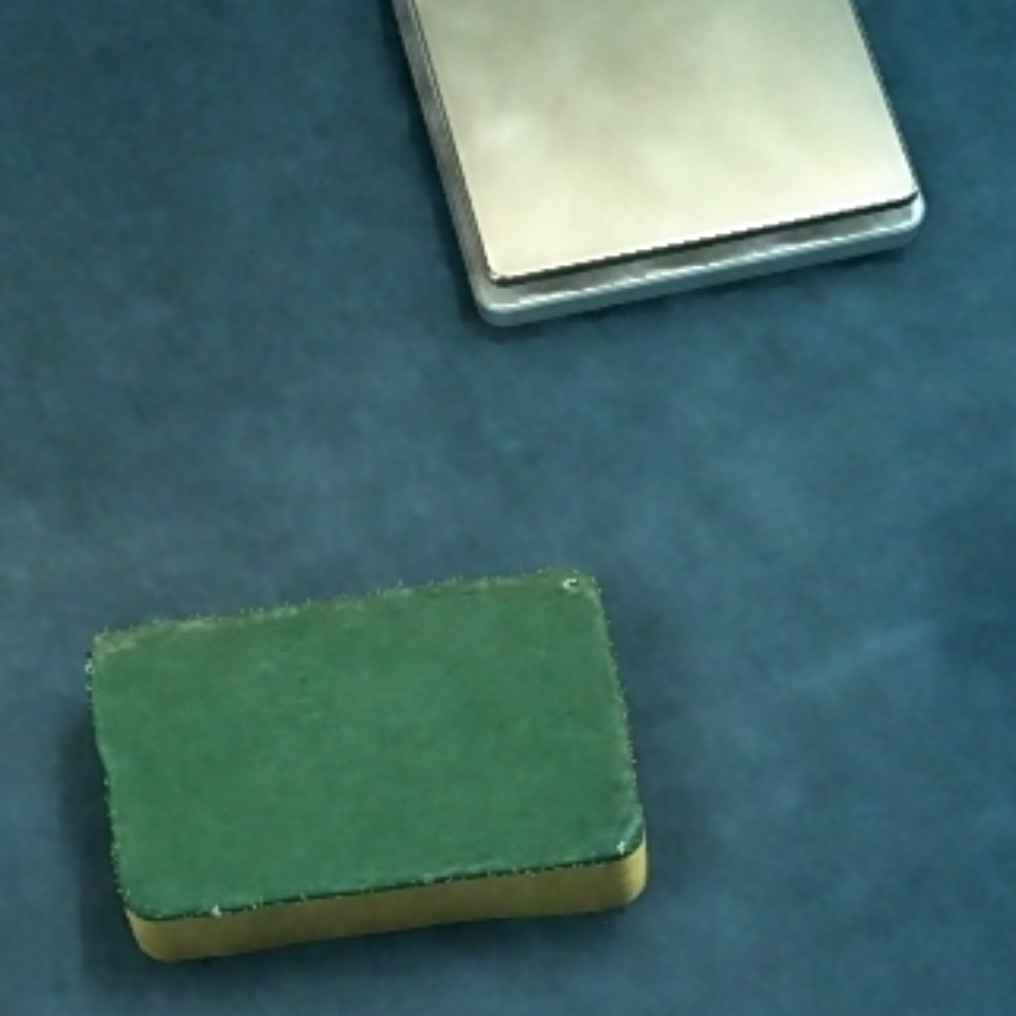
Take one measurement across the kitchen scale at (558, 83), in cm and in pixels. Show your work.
Actual size ≈ 10.2 cm
Edge pixels: (424, 115), (861, 25)
Apparent size = √((861 - 424)² + (115 - 25)²) = 446 px
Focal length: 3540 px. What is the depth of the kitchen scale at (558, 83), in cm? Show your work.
Distance from the camera = focal length × actual size / apparent size = 3540 × 10.2 / 446 = 81.0 cm
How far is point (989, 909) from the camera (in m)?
0.723
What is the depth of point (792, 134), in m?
0.799
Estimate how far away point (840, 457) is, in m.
0.778
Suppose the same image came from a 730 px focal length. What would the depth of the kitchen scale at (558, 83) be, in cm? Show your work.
Distance from the camera = focal length × actual size / apparent size = 730 × 10.2 / 446 = 16.7 cm
